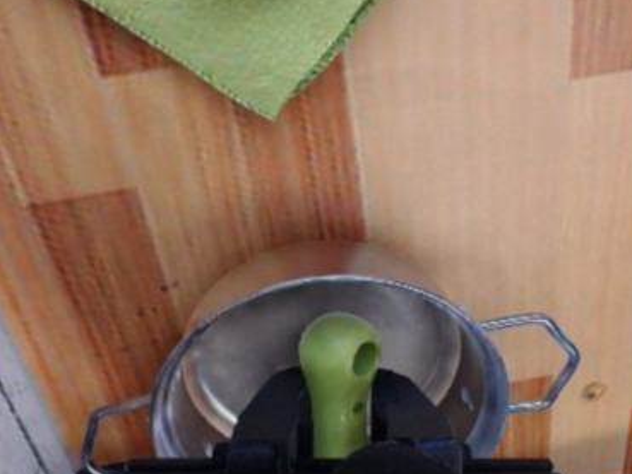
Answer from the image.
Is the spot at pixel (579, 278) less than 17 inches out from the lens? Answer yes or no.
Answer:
Yes.
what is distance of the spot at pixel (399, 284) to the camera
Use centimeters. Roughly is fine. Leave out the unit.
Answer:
15
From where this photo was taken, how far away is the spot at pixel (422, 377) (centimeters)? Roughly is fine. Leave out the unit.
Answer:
21
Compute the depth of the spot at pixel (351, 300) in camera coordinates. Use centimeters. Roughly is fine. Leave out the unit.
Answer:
19
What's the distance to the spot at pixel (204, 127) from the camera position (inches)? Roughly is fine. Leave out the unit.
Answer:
6
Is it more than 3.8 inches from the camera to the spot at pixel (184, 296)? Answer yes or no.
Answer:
Yes.
